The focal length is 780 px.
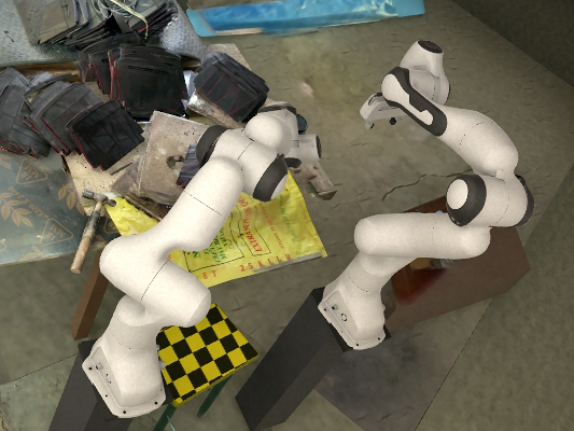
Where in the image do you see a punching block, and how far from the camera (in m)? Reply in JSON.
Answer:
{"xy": [171, 130], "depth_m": 2.410}

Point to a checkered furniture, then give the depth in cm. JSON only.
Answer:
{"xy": [203, 411], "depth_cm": 263.8}

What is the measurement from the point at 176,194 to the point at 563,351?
206.7cm

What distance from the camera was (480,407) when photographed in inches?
123.11

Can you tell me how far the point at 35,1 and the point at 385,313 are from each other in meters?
1.675

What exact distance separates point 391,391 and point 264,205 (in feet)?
3.388

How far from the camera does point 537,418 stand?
10.487ft

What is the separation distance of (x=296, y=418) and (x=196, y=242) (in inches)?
54.20

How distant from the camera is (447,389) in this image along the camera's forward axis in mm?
3123

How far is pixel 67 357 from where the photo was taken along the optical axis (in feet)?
8.658

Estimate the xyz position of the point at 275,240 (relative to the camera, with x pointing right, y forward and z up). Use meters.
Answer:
(-0.036, 2.403, -0.077)

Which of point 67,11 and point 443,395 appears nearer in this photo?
point 67,11

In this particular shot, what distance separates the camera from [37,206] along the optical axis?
6.803ft

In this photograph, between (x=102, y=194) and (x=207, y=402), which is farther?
(x=207, y=402)

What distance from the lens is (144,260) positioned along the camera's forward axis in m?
1.614

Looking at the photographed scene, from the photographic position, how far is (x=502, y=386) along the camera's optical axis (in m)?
3.232

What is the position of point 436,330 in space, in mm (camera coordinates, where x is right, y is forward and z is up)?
(625, 3288, -479)

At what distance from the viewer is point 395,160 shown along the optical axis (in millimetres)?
3847

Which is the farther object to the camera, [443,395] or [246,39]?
[246,39]
